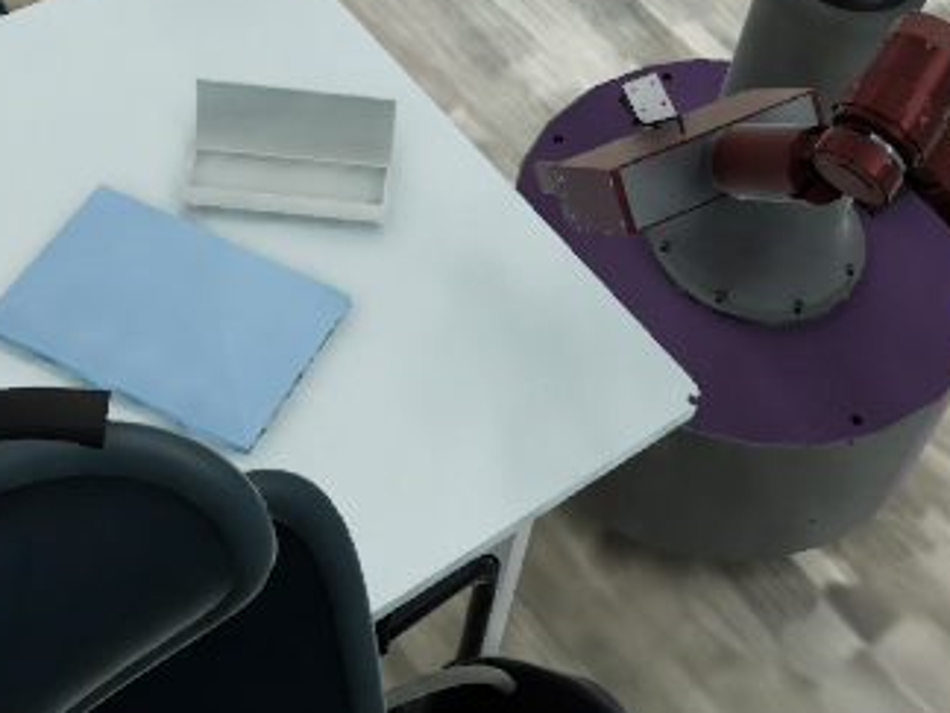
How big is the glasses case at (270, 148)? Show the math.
True span ~ 15.2 cm
Edge pixels: (193, 140), (392, 161)
Apparent span = sqrt((392 - 193)**2 + (161 - 140)**2) = 200 px
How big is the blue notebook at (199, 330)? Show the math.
True span ~ 21.3 cm
Edge pixels: (34, 258), (301, 375)
Apparent span = sqrt((301 - 34)**2 + (375 - 258)**2) = 292 px
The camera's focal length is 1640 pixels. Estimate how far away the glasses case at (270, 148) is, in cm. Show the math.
Distance from the camera = focal length * true span / apparent span = 1640 * 15.2 / 200 = 124.6 cm
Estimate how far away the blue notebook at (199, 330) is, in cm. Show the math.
Distance from the camera = focal length * true span / apparent span = 1640 * 21.3 / 292 = 119.6 cm
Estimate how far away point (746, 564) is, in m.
1.96
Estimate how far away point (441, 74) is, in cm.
237.9
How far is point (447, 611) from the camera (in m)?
1.86
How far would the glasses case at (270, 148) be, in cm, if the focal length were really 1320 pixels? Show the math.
Distance from the camera = focal length * true span / apparent span = 1320 * 15.2 / 200 = 100.3 cm
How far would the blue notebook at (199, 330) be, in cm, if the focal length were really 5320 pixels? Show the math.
Distance from the camera = focal length * true span / apparent span = 5320 * 21.3 / 292 = 388.1 cm
